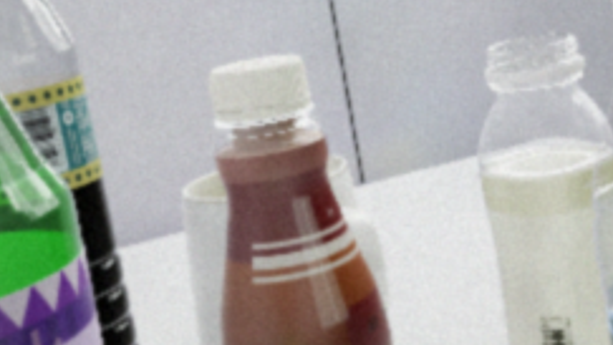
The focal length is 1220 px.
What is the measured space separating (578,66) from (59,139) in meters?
0.21

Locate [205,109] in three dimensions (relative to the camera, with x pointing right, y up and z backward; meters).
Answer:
(-0.076, 0.048, -0.930)

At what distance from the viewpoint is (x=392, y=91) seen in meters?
0.99

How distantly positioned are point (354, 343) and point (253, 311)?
0.112 feet

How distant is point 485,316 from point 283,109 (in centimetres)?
26.0

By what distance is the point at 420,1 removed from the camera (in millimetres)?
1000

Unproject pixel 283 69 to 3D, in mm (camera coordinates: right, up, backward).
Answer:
(-7, 33, -386)

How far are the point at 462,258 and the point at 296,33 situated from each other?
0.989 feet

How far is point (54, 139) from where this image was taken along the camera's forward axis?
1.635 feet

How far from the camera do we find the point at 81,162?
509mm

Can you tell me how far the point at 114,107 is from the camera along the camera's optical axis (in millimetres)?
904

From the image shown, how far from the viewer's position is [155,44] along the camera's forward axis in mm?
909

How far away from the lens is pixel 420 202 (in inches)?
33.94

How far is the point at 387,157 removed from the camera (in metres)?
1.00

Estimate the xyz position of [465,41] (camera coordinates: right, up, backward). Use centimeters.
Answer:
(13.5, 11.2, -102.8)

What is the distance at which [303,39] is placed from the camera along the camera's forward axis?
3.124 feet

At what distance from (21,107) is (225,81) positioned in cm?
13.5

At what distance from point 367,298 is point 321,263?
0.02 meters
